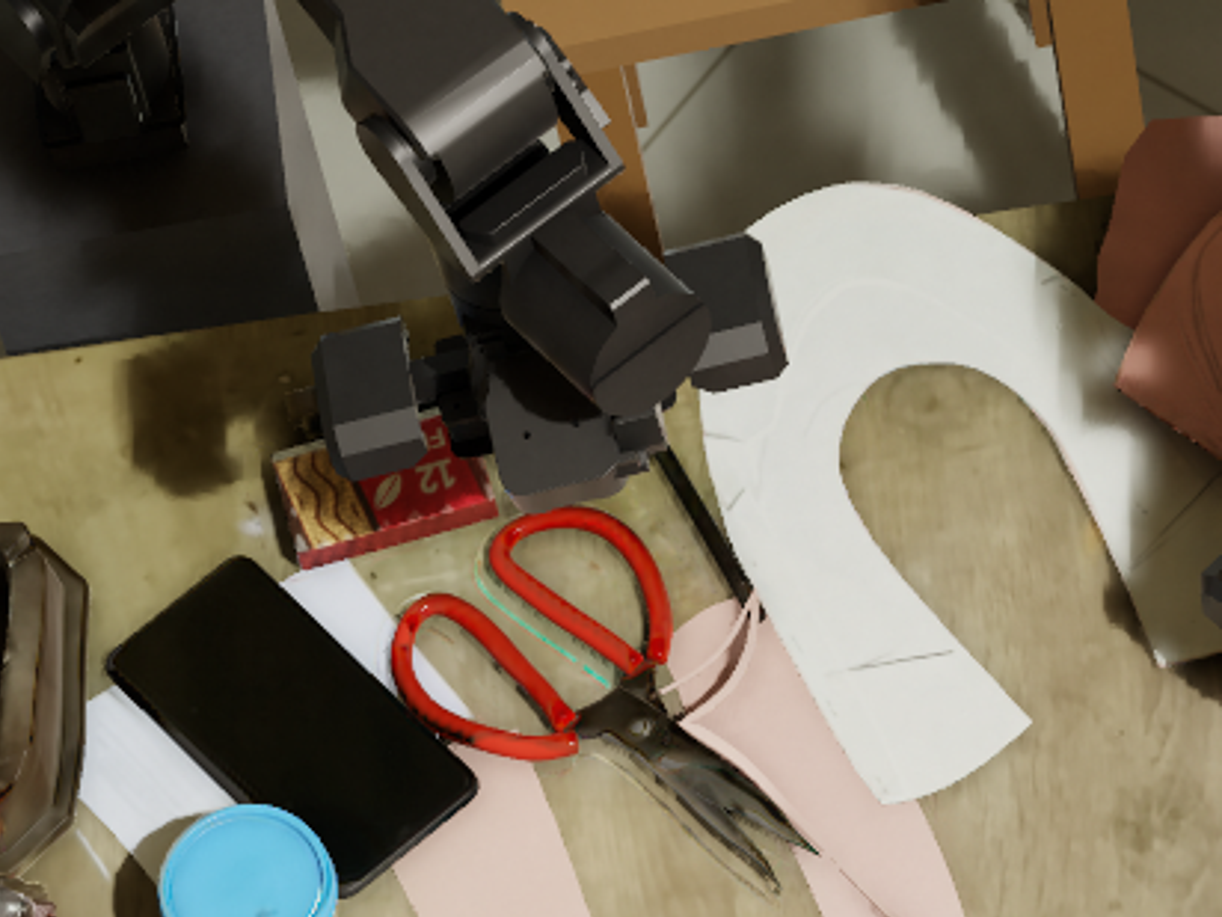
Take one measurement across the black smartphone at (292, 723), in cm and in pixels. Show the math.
Physical size ~ 8.1 cm
Edge pixels: (225, 793), (356, 658)
Size in pixels = sqrt((356 - 225)**2 + (793 - 658)**2) = 188 px
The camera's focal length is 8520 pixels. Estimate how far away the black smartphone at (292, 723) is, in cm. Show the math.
Depth = focal length * physical size / size in pixels = 8520 * 8.1 / 188 = 367.1 cm
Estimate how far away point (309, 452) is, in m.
3.618
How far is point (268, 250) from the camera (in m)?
3.736
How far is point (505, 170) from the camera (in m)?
3.317
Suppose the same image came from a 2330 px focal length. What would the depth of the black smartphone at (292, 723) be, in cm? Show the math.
Depth = focal length * physical size / size in pixels = 2330 * 8.1 / 188 = 100.4 cm
